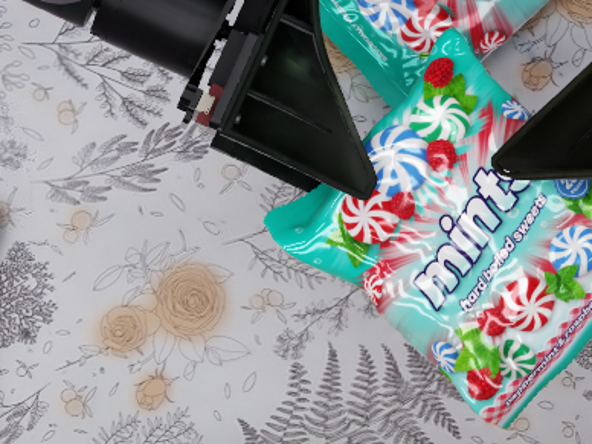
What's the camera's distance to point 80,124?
1.75 m
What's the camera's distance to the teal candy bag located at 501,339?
1.45 m
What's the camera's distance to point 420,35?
1.73 m
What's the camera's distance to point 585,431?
1.73 m
